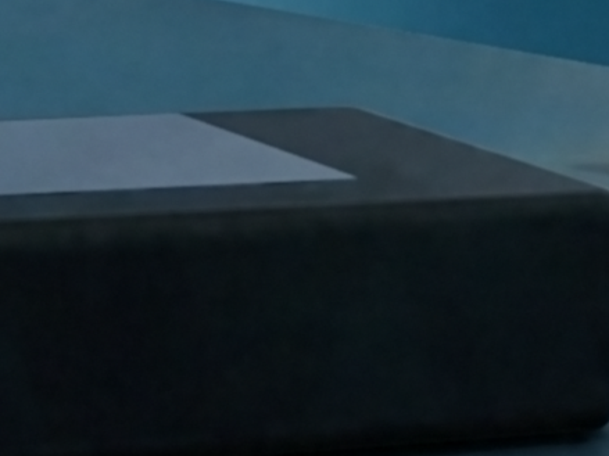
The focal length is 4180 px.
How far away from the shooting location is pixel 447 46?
942 mm

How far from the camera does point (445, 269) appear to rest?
56.5cm

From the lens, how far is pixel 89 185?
0.564 meters

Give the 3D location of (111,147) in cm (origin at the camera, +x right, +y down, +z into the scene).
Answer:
(-2.7, -1.1, 59.5)

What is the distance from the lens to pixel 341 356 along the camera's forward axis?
0.561 meters

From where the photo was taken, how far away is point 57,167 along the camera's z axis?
57.7 centimetres

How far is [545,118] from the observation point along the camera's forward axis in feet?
2.785

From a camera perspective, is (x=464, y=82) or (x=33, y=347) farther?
(x=464, y=82)

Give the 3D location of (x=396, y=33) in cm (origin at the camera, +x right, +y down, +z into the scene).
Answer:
(2.1, -4.5, 95.9)

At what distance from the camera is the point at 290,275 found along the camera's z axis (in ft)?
1.822

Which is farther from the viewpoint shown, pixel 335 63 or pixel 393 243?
pixel 335 63

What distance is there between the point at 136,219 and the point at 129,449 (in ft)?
0.100

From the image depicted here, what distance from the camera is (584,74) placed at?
0.908 metres

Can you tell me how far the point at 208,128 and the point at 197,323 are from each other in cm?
7.0

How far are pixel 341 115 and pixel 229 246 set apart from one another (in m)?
0.088

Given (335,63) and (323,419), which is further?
(335,63)

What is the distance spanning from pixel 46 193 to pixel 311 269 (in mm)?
37
